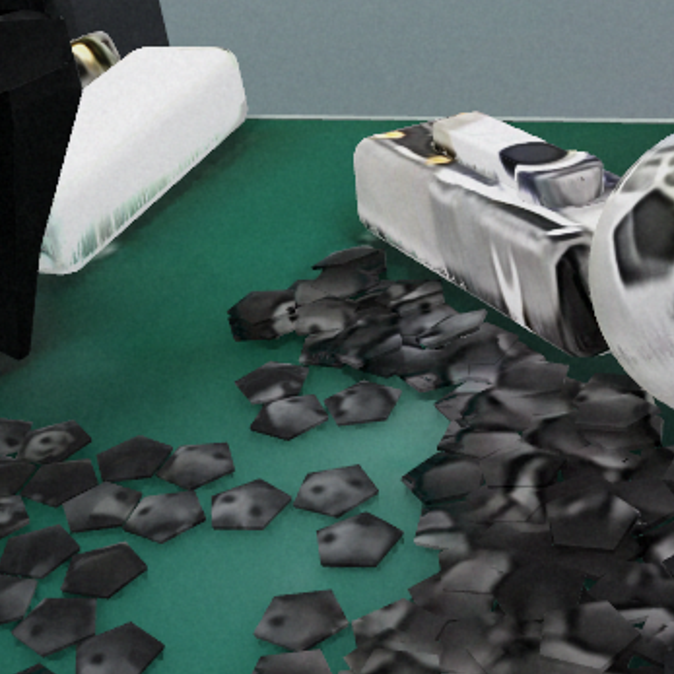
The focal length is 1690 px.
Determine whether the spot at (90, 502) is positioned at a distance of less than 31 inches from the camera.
yep
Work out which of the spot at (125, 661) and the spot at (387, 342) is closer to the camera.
the spot at (125, 661)
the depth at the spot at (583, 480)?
13.6 inches
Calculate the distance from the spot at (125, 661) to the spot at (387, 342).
4.5 inches
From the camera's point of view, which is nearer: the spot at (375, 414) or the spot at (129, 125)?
the spot at (375, 414)
